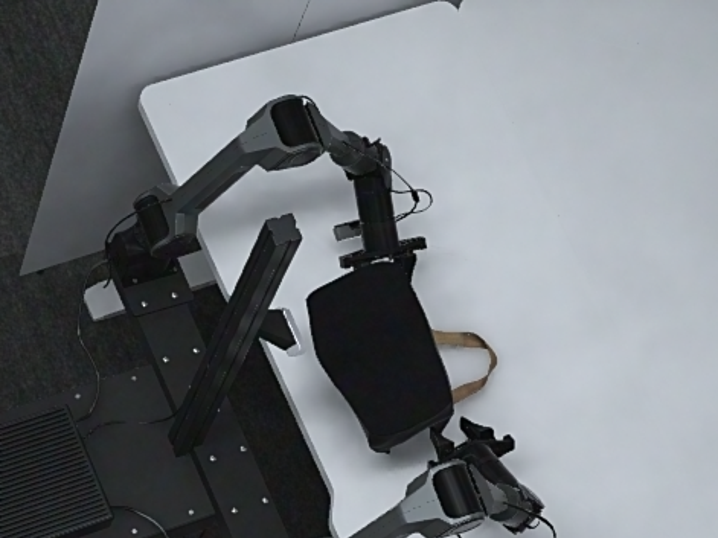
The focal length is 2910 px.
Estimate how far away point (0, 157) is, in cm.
548.9
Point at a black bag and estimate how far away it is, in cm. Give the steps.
Location: (395, 389)
Edges: (355, 270), (446, 424)
Apparent size = √((446 − 355)² + (424 − 270)²) = 179 px
Actual size ≈ 28.1 cm
Depth = focal length × actual size / apparent size = 2910 × 28.1 / 179 = 456.8 cm
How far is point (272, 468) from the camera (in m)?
5.392
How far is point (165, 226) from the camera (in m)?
4.484
